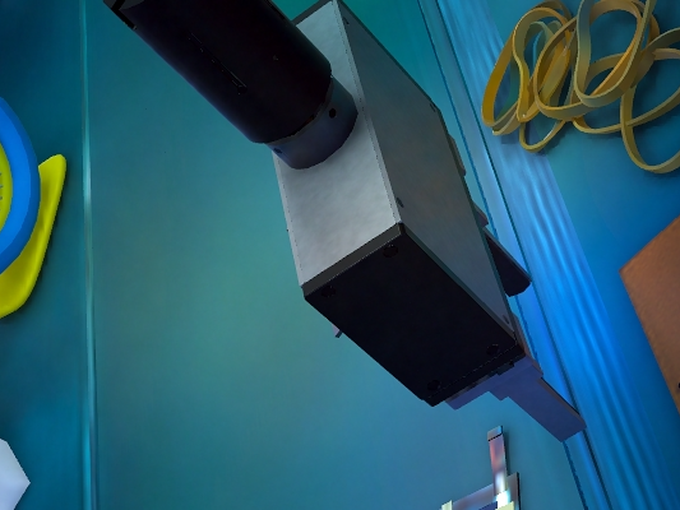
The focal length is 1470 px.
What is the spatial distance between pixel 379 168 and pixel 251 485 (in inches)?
18.59

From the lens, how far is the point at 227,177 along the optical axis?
1161mm

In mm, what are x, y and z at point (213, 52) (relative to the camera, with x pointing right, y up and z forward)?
(-43, 69, 502)

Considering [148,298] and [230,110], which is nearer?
[230,110]

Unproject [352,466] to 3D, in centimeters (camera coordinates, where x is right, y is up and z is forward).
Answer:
(0.8, -12.6, 87.4)

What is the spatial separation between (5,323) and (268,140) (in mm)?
925

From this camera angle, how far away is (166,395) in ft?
3.60

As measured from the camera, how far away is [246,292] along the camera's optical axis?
1.06 metres

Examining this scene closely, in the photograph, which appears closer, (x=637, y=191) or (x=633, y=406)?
(x=633, y=406)

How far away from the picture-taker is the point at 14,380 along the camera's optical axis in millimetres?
1331

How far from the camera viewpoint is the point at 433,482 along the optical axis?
808 mm

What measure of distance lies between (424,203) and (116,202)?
2.671 ft

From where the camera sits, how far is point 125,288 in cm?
123.2

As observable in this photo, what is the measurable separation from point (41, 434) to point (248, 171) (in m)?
0.30

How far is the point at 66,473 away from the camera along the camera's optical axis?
45.99 inches

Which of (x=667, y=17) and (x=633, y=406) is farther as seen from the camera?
(x=667, y=17)

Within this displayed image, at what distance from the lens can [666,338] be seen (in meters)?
0.69
